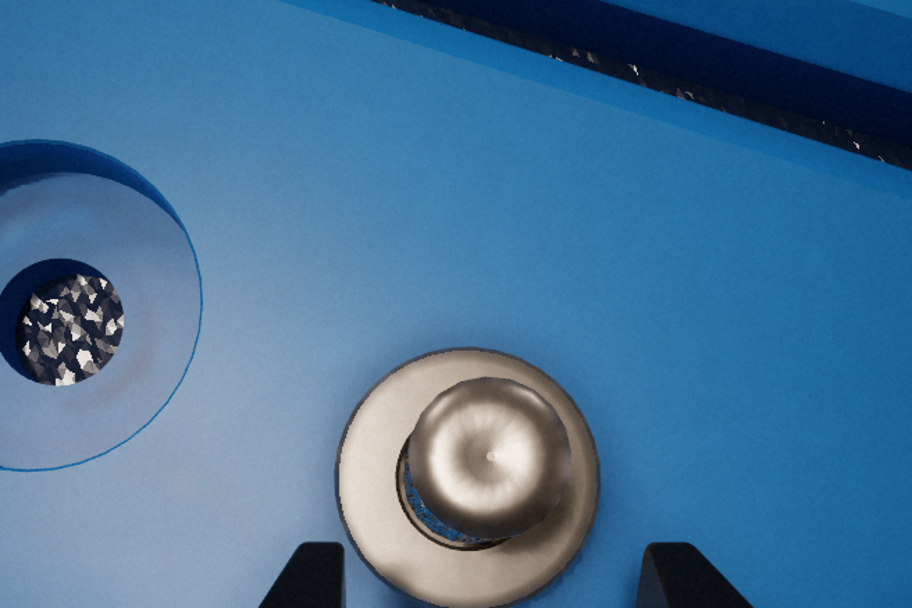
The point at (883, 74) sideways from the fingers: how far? 62 mm right
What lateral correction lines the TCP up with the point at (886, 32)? 61 mm right
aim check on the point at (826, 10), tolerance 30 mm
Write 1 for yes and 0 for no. 0
